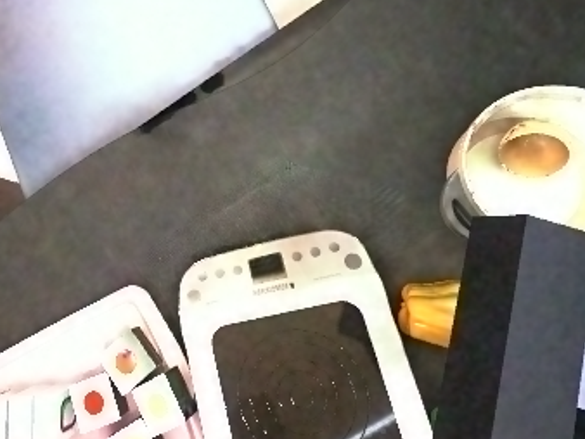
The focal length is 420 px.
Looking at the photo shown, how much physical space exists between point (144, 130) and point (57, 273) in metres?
0.16

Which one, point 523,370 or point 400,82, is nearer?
point 523,370

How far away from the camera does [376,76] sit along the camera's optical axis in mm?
388

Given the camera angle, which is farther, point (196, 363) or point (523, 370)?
point (196, 363)

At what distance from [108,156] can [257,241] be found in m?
0.17

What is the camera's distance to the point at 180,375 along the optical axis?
341 mm

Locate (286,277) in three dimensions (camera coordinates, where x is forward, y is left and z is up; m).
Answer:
(0.338, 0.013, -0.042)

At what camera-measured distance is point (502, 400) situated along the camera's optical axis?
6.24 inches

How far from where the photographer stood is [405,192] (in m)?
0.38

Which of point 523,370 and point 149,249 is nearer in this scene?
point 523,370

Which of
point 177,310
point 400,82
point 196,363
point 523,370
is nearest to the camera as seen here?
point 523,370

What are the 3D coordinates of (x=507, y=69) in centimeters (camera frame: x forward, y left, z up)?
(39.1, -16.5, 12.9)

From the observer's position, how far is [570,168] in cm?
38.1

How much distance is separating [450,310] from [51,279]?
0.33 metres

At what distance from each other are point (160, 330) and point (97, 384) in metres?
0.07

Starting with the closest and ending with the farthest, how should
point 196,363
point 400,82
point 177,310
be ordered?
point 196,363 < point 177,310 < point 400,82

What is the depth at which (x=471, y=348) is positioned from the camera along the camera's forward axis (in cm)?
17.2

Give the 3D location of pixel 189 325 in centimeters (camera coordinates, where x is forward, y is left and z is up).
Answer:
(32.8, 8.7, -8.2)

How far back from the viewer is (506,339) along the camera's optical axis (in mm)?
160

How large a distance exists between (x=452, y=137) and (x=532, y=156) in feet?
0.18

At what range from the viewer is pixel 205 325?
32.9 cm

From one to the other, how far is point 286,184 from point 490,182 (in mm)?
155

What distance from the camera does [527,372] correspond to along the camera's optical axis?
16.1cm
